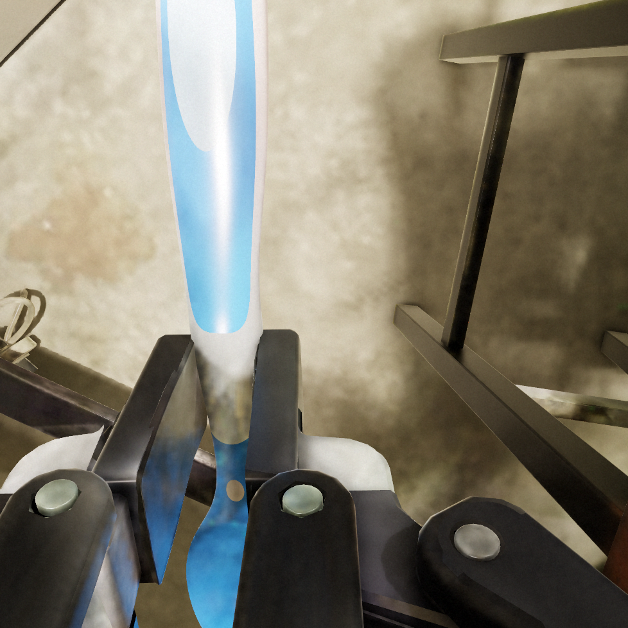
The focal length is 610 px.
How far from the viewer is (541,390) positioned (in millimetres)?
632

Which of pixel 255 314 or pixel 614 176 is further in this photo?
pixel 614 176

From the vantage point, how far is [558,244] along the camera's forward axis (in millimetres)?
958

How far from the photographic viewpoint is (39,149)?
95.7cm

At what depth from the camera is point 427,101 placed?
909mm

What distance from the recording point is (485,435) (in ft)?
3.44

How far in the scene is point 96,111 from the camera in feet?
3.07

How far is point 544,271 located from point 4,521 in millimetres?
994

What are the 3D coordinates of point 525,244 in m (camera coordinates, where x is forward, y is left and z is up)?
(0.960, -0.334, 0.109)

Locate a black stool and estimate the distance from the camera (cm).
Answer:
[605,503], 39.1 cm

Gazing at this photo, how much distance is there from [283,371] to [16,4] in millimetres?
923

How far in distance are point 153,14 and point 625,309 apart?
33.99 inches

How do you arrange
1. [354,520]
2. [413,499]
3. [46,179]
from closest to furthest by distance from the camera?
1. [354,520]
2. [46,179]
3. [413,499]

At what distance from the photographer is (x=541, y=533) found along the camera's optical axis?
0.06m

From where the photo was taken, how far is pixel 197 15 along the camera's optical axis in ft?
0.28

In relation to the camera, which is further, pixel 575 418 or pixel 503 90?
pixel 503 90

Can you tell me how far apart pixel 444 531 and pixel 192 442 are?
55 millimetres

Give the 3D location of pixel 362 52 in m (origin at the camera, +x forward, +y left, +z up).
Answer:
(0.895, -0.072, 0.386)
